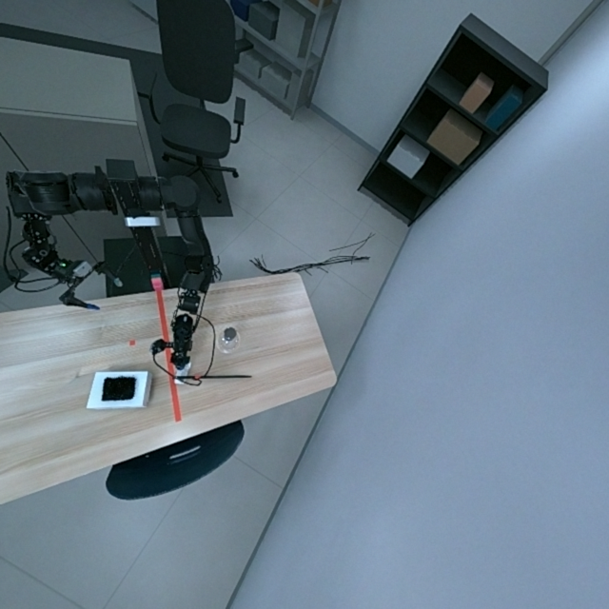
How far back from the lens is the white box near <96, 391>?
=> The depth is 83.2 cm.
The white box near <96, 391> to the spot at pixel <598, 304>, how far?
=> roughly 142.5 cm
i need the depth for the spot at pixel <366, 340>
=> 190.2 cm or so.
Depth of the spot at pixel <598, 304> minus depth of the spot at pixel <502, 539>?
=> The spot at pixel <598, 304> is 10.9 cm farther back.
